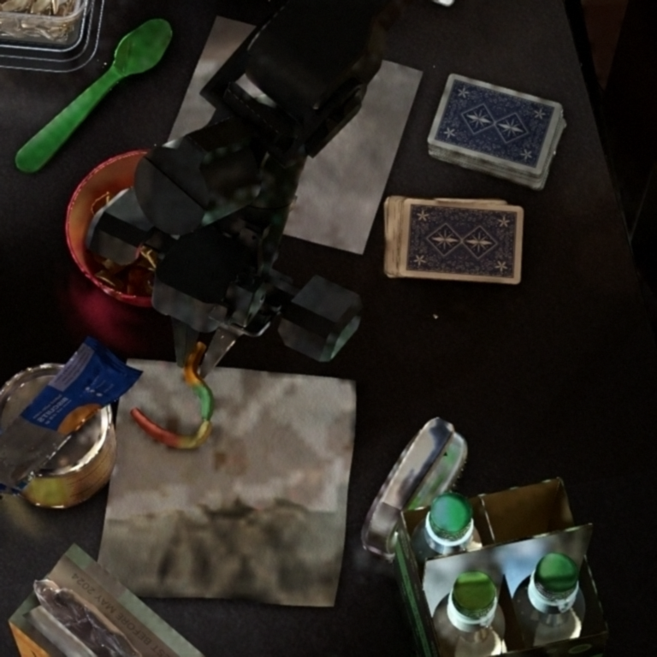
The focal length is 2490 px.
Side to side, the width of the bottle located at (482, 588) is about 0.1ft.
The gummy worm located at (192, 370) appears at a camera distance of 5.7ft.
